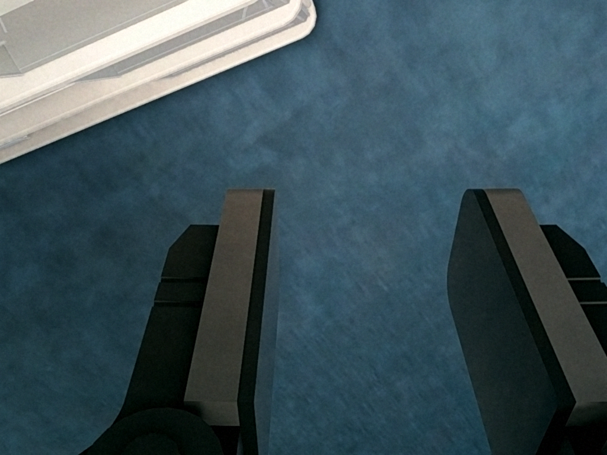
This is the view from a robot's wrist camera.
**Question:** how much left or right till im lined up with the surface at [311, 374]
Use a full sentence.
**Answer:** Centering the tool tip on the surface at [311, 374] calls for a sideways translation of 0.6 cm left.

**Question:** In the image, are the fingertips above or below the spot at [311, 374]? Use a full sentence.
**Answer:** In the image, the fingertips are above the spot at [311, 374].

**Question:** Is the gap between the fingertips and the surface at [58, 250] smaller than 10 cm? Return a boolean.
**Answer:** False

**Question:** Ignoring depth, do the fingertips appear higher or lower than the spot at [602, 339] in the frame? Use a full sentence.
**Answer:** The fingertips are higher in the frame.

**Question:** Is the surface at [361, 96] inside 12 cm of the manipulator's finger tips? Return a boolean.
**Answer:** False

